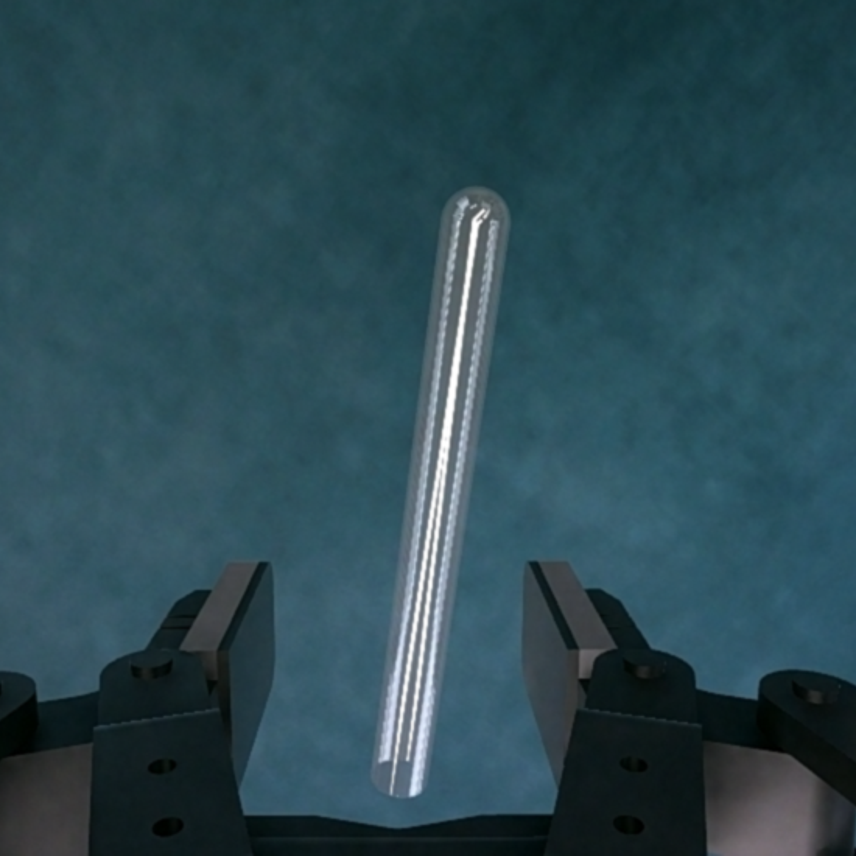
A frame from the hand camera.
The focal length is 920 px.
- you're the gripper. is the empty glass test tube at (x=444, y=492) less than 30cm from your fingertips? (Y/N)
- Y
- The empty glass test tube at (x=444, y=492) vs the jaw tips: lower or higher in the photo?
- Higher
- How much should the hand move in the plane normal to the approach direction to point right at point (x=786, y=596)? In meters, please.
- 0.13m right, 0.06m down
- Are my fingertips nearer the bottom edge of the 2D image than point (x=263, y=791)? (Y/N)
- N
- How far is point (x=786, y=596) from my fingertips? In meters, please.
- About 0.21m
